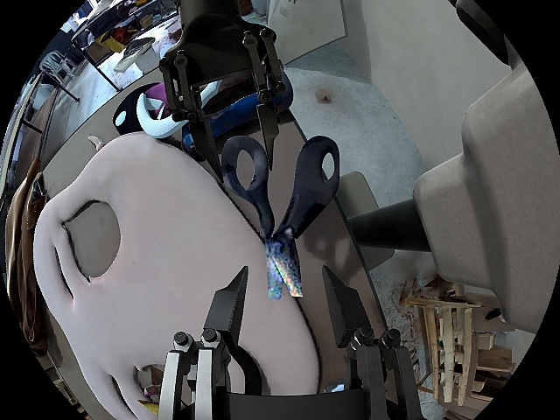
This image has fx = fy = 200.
line length the spot at <201, 271> to the scissors near <301, 214> (cm):
19
line length the spot at <202, 201> to the spot at <122, 214> (cm):
17
line length the spot at <221, 213> to the spot at <222, 318> (cm):
21
line length the spot at <436, 178> to the spot at <387, 240> (cm):
27
the scissors near <301, 214> range from camera (cm):
16
depth separation the spot at <201, 271> to the spot at <387, 240> (cm):
18
the spot at <202, 201> distance from viewpoint (cm):
28
shallower of the spot at <222, 318> and the spot at <122, 214>:
spot at <222, 318>
